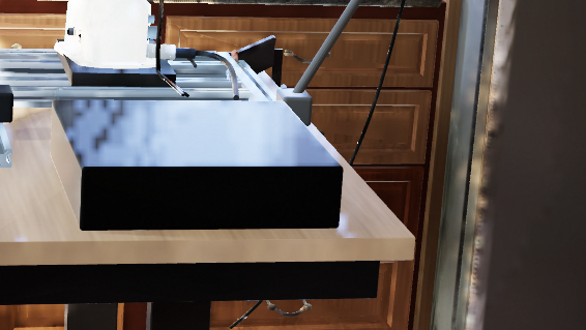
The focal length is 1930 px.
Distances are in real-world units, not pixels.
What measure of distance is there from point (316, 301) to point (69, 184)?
1.409m

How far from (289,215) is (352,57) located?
4.153 feet

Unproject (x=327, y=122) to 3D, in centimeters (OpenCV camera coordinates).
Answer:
(7.0, -8.6, 390.3)

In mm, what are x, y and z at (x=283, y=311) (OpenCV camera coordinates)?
(-20, 301, 3954)

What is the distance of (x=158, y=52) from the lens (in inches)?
128.10

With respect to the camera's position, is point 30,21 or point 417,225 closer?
point 30,21

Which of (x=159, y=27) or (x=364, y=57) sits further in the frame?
(x=364, y=57)

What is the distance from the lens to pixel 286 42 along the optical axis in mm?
3828

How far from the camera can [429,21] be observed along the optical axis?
389.6 centimetres

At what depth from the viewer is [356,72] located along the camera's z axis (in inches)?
153.28

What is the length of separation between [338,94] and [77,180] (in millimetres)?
1345

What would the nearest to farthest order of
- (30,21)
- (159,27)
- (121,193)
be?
(121,193) → (159,27) → (30,21)

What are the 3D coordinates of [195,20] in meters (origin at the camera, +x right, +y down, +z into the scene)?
(-0.191, -0.282, 3.765)

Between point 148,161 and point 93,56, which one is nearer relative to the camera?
point 148,161

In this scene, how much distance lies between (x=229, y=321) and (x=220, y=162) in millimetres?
1407

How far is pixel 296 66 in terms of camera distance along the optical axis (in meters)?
3.849

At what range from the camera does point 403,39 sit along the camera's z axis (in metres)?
3.890

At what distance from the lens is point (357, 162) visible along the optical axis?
3.947m

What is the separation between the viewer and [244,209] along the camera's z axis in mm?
2628

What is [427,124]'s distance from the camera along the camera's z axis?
3.958 meters

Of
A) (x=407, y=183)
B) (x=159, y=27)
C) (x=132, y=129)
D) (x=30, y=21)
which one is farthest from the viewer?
(x=407, y=183)

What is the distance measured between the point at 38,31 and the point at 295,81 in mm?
524

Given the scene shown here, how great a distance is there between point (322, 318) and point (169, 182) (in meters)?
1.497
